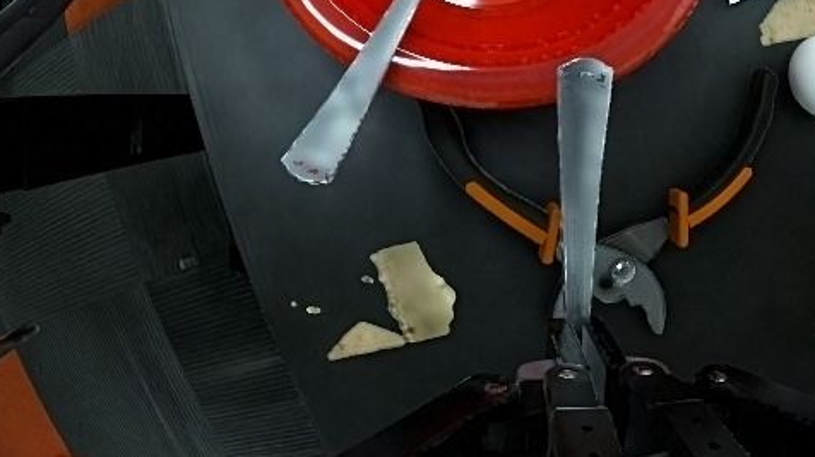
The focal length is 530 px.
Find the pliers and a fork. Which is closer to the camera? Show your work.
Pliers: pixel (627, 279), depth: about 22.6 cm
Fork: pixel (577, 146), depth: about 15.1 cm
Comparison: 15.1 < 22.6
Closer to the camera: fork
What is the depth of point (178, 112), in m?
0.591
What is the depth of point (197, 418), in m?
1.125
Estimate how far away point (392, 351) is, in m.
0.252
